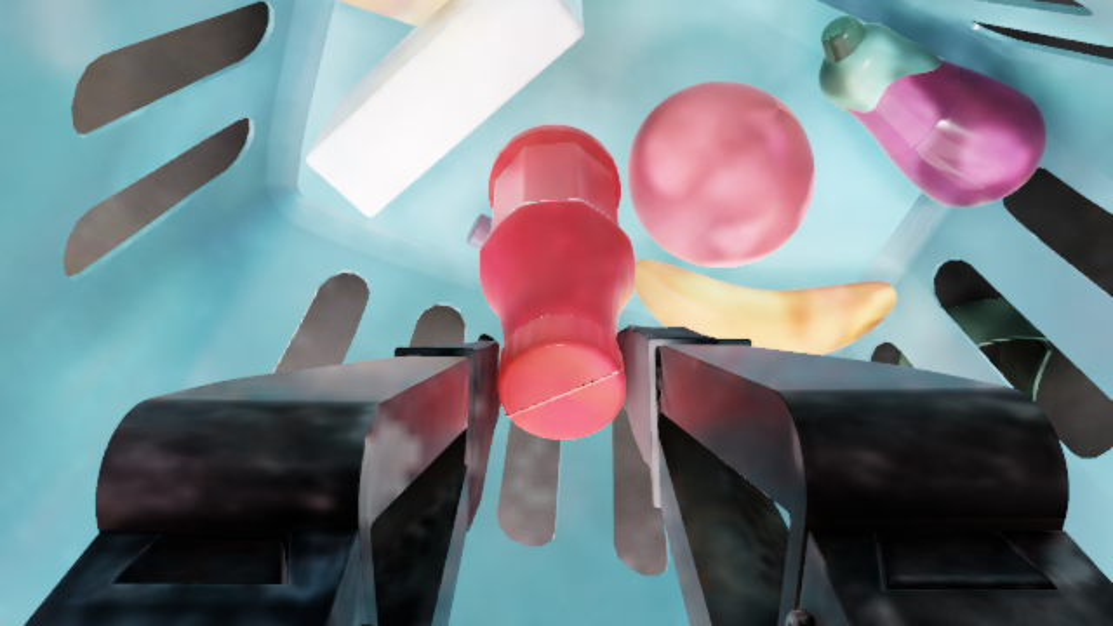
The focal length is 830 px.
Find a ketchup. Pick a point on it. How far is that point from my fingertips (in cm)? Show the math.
Where the fingertips would meet: pixel (557, 347), depth ≈ 14.2 cm
Ketchup: pixel (579, 247), depth ≈ 14.4 cm
Ahead = object depth - fingertip depth = 14.4 - 14.2 = 0.2 cm
Right of the fingertips ≈ 0.4 cm
Down from the fingertips ≈ -1.7 cm
Distance = √(ahead² + right² + down²) = √(0.2² + 0.4² + (-1.7)²) = 1.8 cm
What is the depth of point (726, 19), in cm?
20.5
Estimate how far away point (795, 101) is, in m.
0.217
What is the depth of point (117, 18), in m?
0.137
